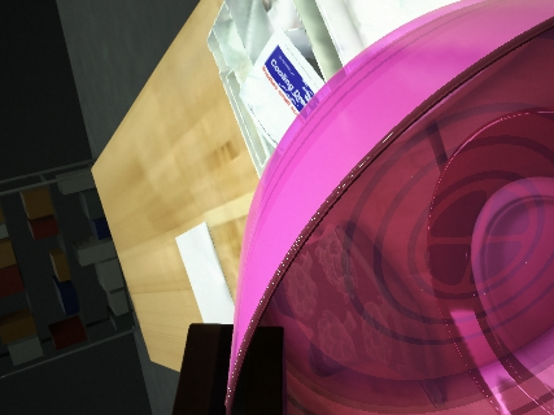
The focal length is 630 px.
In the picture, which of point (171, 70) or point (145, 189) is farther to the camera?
point (145, 189)

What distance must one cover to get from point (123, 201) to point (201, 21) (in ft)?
2.752

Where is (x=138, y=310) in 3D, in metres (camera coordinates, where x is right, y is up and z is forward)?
(-0.401, -0.298, 1.843)

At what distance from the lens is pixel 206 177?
3.307ft

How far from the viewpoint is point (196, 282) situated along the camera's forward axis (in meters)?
1.214

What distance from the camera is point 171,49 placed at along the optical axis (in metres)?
0.991

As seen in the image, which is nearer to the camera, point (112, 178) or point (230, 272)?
point (230, 272)

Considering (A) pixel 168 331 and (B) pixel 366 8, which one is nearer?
(B) pixel 366 8

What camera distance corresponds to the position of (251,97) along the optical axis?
0.646 metres

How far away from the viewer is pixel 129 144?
1.400 m

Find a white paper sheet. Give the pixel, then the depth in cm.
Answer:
[210, 270], 111.4 cm

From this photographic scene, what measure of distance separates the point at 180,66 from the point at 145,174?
1.358 feet

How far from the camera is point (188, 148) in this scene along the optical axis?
3.440ft

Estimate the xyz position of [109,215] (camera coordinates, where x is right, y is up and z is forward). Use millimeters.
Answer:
(-481, -24, 1834)

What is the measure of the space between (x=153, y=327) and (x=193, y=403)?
169.0 cm

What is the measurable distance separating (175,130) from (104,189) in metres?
0.784

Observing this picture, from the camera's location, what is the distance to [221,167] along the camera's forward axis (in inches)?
37.06

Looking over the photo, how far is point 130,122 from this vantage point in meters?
1.338
